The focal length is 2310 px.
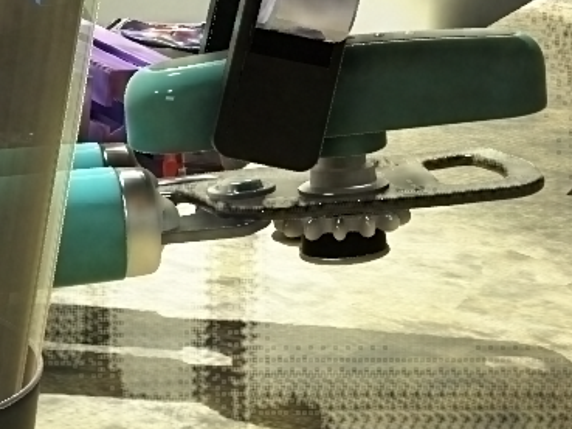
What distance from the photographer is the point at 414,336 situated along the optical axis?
1.672 feet

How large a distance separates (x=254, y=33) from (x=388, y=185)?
0.046 metres

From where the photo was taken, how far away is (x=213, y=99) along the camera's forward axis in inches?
18.10

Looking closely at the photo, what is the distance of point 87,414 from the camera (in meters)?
0.441

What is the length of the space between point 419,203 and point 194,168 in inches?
19.64

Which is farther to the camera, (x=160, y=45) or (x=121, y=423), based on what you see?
(x=160, y=45)

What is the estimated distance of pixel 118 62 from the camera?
106.6 centimetres

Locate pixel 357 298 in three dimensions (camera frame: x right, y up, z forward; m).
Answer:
(0.016, -0.019, 0.534)

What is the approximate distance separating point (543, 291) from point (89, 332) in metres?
0.123

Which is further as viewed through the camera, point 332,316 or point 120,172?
point 332,316

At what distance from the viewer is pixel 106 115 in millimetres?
1074

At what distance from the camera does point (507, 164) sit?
19.59 inches

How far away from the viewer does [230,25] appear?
1.583 ft

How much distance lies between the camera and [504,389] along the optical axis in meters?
0.481

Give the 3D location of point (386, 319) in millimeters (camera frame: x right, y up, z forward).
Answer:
(23, -24, 520)

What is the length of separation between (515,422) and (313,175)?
0.216 feet

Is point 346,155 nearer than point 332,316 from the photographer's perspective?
Yes
